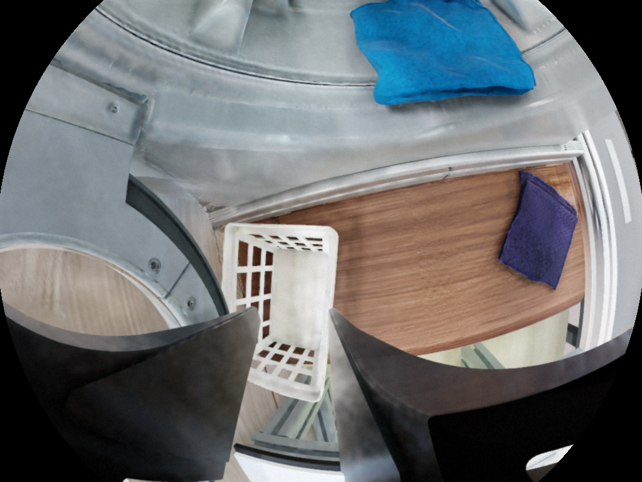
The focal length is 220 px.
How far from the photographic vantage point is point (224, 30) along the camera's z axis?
0.07m

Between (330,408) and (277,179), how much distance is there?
377 millimetres

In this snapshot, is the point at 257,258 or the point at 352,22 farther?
the point at 257,258

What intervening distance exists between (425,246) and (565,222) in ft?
0.62

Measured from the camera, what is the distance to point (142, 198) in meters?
0.07

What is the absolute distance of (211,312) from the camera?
0.390 feet

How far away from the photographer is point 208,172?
0.12m

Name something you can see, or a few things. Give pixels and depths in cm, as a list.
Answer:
- blue towel (456, 66): 8.3 cm
- white plastic basket (309, 299): 22.6 cm
- purple towel (548, 232): 15.3 cm

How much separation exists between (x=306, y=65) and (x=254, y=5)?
67mm

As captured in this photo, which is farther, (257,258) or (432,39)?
(257,258)

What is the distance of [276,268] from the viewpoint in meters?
0.24

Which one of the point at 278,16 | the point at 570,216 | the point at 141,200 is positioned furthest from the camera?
the point at 570,216

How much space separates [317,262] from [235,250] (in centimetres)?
8.2

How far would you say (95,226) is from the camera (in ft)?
0.17

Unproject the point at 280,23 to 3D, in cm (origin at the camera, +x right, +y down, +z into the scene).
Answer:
(-2.7, -14.7, 9.8)

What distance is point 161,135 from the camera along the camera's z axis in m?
0.07

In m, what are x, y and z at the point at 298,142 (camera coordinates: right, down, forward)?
(-0.013, -0.056, 0.118)

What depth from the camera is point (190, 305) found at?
103 millimetres
